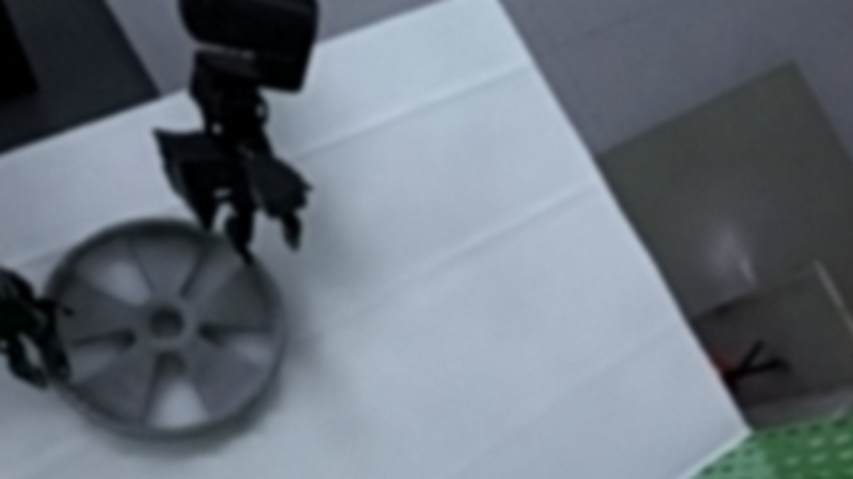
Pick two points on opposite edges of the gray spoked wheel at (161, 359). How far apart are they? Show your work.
Physical size ≈ 29.0 cm
Edges: (161, 217), (161, 441)
Size in the image = 441 - 217 = 224 px
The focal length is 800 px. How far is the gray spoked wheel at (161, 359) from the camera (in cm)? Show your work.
Depth = focal length * physical size / size in the image = 800 * 29.0 / 224 = 103.6 cm
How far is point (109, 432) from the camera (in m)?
1.010
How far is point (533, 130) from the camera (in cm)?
130.9
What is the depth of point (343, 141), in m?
1.192
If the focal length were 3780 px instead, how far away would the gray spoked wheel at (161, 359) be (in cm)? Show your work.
Depth = focal length * physical size / size in the image = 3780 * 29.0 / 224 = 489.4 cm
